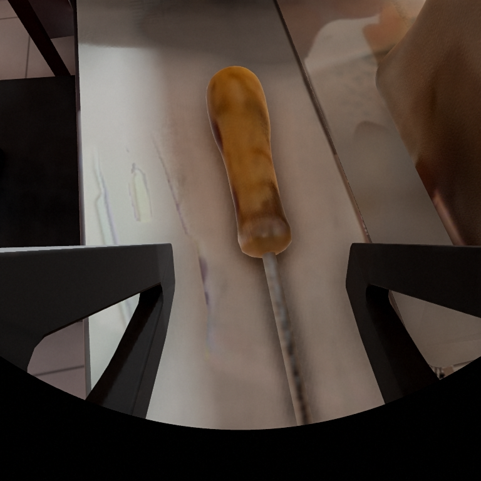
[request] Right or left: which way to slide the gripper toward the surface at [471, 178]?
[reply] right
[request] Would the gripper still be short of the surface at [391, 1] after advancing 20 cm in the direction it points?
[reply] no
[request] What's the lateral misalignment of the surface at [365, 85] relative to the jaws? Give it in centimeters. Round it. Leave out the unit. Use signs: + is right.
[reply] 6
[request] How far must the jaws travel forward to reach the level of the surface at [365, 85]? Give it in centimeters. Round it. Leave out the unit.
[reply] 9
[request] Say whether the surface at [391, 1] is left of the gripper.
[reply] no
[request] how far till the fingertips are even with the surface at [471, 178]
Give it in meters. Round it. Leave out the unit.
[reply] 0.03
